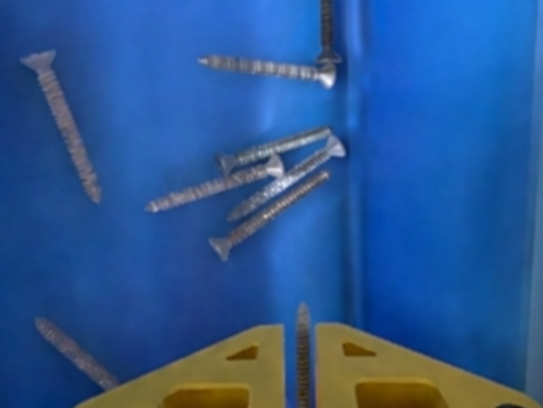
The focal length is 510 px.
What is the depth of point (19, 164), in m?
0.09
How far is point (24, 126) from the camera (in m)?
0.09
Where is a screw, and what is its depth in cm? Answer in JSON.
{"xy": [271, 67], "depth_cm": 10.6}
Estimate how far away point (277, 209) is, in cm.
11.3
